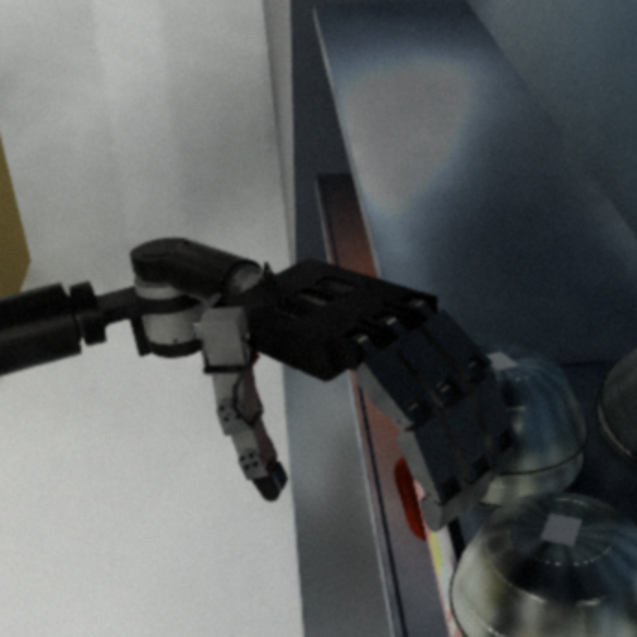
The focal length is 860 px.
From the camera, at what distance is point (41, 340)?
79.6 cm

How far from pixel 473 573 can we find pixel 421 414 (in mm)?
116

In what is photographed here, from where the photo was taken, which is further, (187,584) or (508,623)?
(187,584)

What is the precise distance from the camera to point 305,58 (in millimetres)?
1911

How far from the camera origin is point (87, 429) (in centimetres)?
207.7

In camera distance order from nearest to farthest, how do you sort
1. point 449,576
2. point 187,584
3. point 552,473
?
point 449,576 → point 552,473 → point 187,584

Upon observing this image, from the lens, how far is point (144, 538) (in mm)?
1808

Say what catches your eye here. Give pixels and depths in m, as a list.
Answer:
- wide steel bowl (530, 600): 0.551 m

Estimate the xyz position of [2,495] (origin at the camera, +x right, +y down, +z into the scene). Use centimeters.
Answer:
(-70.2, 39.5, 190.6)

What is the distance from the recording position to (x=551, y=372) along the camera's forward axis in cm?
72.1

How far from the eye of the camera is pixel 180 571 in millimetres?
1739

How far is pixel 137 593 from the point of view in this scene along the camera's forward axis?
5.563 ft

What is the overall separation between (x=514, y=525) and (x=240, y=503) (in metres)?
1.353

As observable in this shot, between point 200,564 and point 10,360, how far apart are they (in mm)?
1069

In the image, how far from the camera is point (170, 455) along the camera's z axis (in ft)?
6.582

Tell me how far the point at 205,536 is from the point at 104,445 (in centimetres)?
38.2

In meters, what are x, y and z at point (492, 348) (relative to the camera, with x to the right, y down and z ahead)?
(0.152, 0.026, 0.755)
